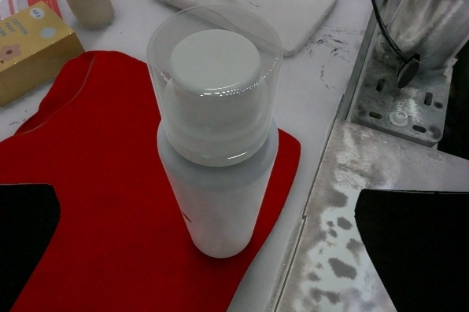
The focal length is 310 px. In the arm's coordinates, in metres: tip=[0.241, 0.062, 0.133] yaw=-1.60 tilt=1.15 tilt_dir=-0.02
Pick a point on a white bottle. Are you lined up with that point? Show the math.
White bottle: at (214, 207)
Spot straight below the gripper: (221, 263)
Offset right in the image ≈ 0.001 m
Offset up in the image ≈ 0.002 m
Image right, in the arm's axes = (cos(yaw), sin(yaw)) = (cos(-1.60), sin(-1.60)) = (-0.029, -1.000)
Image up, in the arm's axes = (-sin(yaw), cos(yaw)) = (1.000, -0.029)
Move = offset right * image right + offset up * image up = 0.001 * (-0.029, -1.000) + 0.002 * (1.000, -0.029) = (0.002, -0.001) m
New position = tip + move = (0.241, 0.062) + (0.002, -0.001) = (0.243, 0.061) m
Distance to move = sqrt(0.002^2 + (-0.001)^2) = 0.002 m
Lined up (within 0.02 m)? 0.002 < 0.02, so yes
